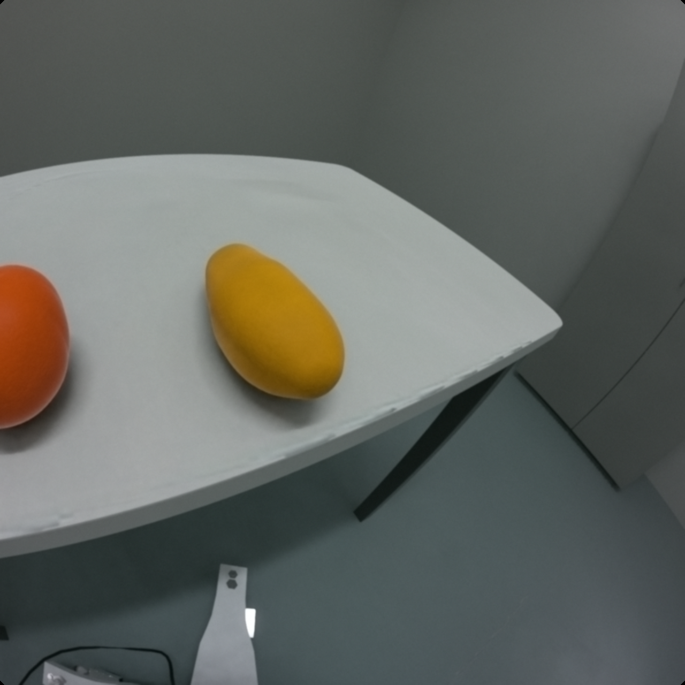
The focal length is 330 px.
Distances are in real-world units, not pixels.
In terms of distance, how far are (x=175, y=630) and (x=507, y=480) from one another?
119.7 centimetres

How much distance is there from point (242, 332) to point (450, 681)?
3.406 feet

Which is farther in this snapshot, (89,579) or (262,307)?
(89,579)

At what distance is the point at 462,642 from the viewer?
0.612 m

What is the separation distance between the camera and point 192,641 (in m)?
0.486

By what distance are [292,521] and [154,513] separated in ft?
2.635

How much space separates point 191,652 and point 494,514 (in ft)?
3.346

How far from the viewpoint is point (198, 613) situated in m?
0.545

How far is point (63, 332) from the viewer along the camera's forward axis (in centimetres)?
11.5

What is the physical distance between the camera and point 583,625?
2.115ft

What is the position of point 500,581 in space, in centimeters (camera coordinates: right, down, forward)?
(50.0, 75.9, 77.8)

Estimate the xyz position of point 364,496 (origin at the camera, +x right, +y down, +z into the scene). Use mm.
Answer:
(67, 465, 924)

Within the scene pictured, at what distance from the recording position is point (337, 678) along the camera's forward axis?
0.500 metres

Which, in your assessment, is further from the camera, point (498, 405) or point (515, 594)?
point (498, 405)

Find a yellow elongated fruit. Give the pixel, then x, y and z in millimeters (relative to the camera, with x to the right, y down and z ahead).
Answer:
(255, 303), at (-39, -18, 144)

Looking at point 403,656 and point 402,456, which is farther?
point 402,456

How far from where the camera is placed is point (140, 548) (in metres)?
0.610

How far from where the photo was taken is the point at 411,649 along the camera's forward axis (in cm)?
58.8
